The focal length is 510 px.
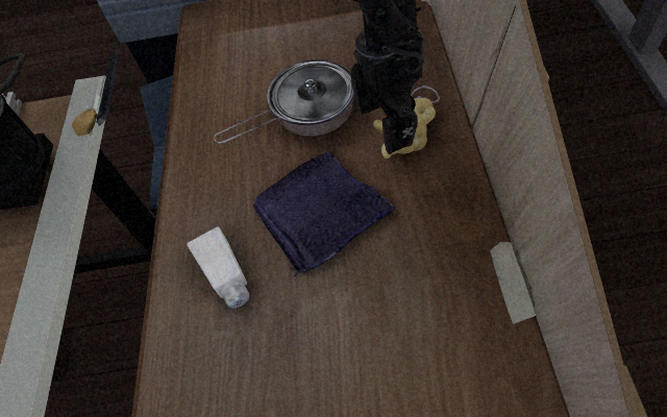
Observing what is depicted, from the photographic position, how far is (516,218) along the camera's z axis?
455mm

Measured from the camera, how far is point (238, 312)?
47.3cm

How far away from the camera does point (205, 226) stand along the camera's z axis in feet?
1.73

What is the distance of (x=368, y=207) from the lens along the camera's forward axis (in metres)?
0.51

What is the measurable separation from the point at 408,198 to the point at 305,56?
0.25 m

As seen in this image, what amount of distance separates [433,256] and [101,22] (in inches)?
72.71

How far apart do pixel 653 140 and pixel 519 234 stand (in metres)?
1.13

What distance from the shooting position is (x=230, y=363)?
0.45 m

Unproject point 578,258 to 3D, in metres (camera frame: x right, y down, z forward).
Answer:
(0.162, 0.033, 0.338)

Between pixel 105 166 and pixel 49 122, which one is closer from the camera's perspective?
pixel 49 122

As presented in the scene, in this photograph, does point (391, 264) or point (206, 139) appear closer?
point (391, 264)

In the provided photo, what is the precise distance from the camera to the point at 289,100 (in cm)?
57.0

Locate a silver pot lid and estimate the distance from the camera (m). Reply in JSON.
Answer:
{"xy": [326, 80], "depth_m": 0.579}

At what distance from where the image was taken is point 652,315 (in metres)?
1.10

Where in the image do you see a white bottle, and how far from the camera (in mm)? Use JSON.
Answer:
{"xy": [216, 261], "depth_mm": 469}

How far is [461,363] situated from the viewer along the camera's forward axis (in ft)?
1.40

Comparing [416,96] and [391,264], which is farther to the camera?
[416,96]

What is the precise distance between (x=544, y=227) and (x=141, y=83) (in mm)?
1571

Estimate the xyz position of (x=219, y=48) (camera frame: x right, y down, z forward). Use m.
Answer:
(-0.152, -0.213, 0.678)

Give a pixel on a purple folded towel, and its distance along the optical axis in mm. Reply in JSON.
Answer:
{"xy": [302, 200], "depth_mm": 520}
